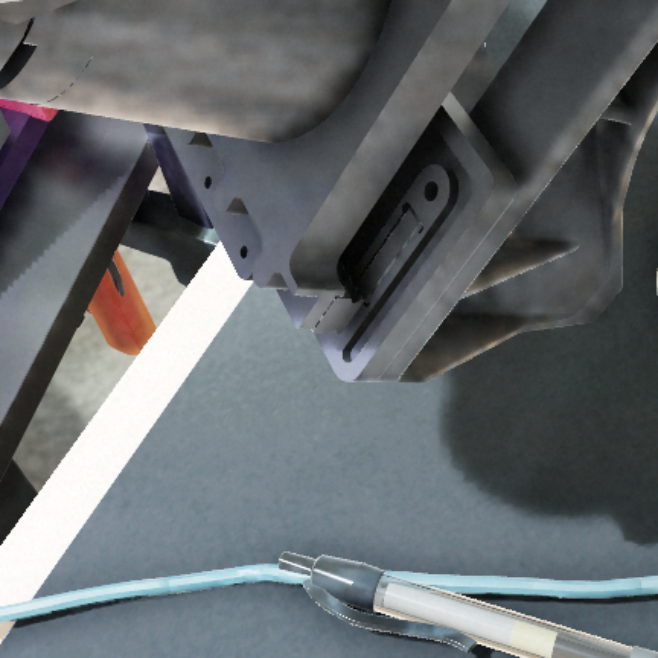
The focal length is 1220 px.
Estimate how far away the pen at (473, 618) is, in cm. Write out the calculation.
Real size ≈ 1.2 cm
Endpoints: (464, 651), (479, 601)
Apparent size = √((479 - 464)² + (651 - 601)²) = 52 px
Distance from the camera = focal length · real size / apparent size = 1220 · 1.2 / 52 = 28.2 cm
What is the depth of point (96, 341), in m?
1.358
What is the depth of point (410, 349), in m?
0.218
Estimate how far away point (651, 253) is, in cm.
35.4
